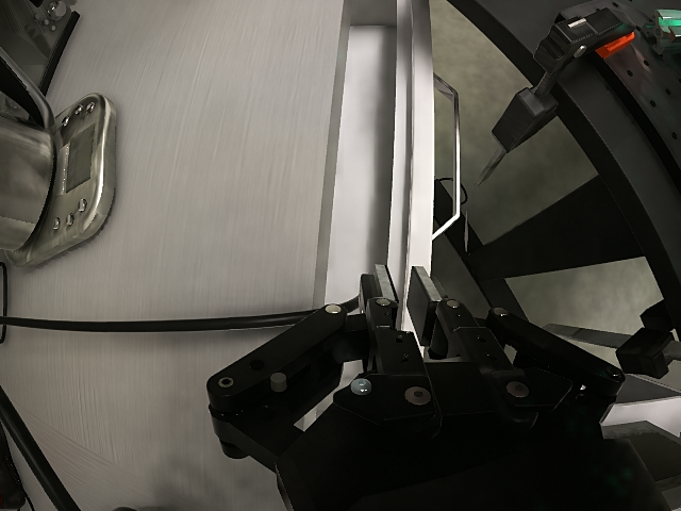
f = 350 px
[request] Could you tell me how far apart the surface at (370,53) and the black cable seen at (209,323) really are? Roughly is fine. Tell me briefly.
[reply] Roughly 43 centimeters in a straight line.
[request] Could you tell me how far apart the surface at (270,439) and the surface at (78,362) really are? Roughly is fine. Tell me briefly.
[reply] Roughly 32 centimeters in a straight line.
[request] Could you tell me how far apart the surface at (505,401) and the surface at (657,210) really are? Roughly is fine. Tell me briefly.
[reply] Roughly 19 centimeters in a straight line.
[request] Could you tell me how far apart the surface at (286,82) and the surface at (223,366) really are? Roughly is fine. Tell me briefly.
[reply] Roughly 22 centimeters in a straight line.
[request] Is the surface at (270,439) in excess of 12 centimeters from the lens? Write 1 for yes and 0 for no.
[reply] 0
[request] Of the black cable seen at (209,323) and the surface at (286,82), which one is farther from the camera? Answer in a sentence.
[reply] That would be the surface at (286,82).
[request] Which one's nearer, the surface at (505,401) or the surface at (78,362)? Answer in a sentence.
[reply] The surface at (505,401) sits closer.
[request] Say whether the surface at (657,210) sits closer to the lens than the surface at (370,53) does. Write 1 for yes and 0 for no.
[reply] 1
